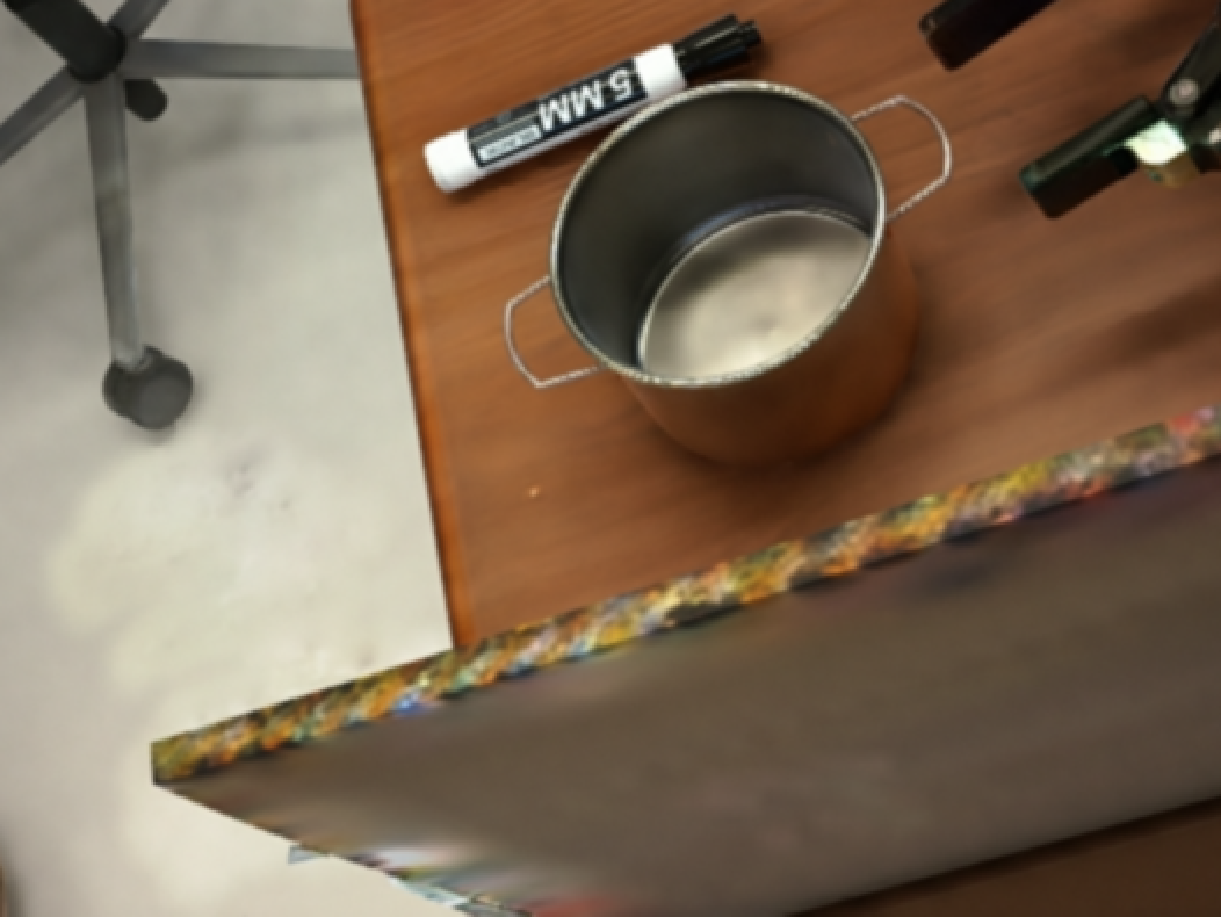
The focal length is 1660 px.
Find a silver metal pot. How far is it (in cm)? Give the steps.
Position in the image: (755, 358)
Opposite edges: (552, 226), (918, 300)
Size in pixels = √((918 − 552)² + (300 − 226)²) = 373 px
Actual size ≈ 10.8 cm
Distance from the camera = focal length × actual size / size in pixels = 1660 × 10.8 / 373 = 48.1 cm
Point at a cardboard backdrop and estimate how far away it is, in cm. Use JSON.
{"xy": [973, 653], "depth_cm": 34.4}
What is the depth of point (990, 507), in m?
0.289
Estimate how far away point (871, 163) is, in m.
0.445
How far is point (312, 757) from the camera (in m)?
0.330
